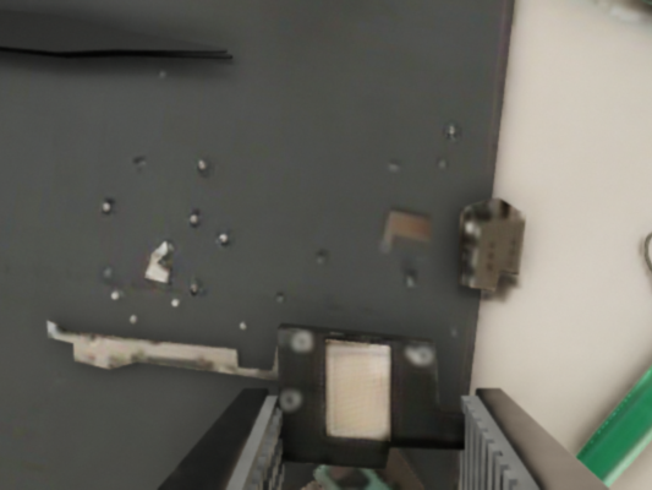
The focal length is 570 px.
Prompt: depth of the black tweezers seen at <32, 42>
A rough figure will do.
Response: Depth: 14 centimetres.

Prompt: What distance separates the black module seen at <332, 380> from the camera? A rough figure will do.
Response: About 10 centimetres from the camera.

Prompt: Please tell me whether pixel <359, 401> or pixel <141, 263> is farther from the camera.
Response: Pixel <141, 263>, it's more distant.

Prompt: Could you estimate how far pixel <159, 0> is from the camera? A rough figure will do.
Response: About 14 centimetres from the camera.

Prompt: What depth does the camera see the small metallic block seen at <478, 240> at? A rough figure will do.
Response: The small metallic block seen at <478, 240> sits about 13 centimetres away.

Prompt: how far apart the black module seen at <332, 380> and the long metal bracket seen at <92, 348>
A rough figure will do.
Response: approx 7 centimetres

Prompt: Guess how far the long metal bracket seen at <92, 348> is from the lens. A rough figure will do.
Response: The long metal bracket seen at <92, 348> sits about 14 centimetres away.

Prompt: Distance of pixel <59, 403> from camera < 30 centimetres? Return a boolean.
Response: true

